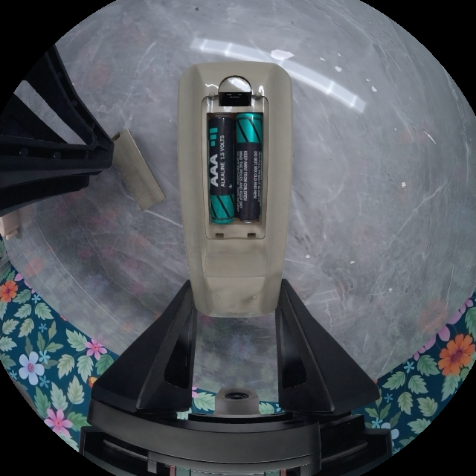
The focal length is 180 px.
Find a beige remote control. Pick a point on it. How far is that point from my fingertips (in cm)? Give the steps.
Where the fingertips would meet: at (236, 287), depth ≈ 10.6 cm
Beige remote control: at (250, 249), depth ≈ 7.7 cm
Ahead = object depth - fingertip depth = 7.7 - 10.6 = -2.9 cm
Right of the fingertips ≈ 0.6 cm
Down from the fingertips ≈ -2.4 cm
Straight-line distance = √(ahead² + right² + down²) = √((-2.9)² + 0.6² + (-2.4)²) = 3.8 cm
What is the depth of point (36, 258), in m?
0.19
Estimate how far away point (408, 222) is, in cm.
10.4
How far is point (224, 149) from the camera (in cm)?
6.3
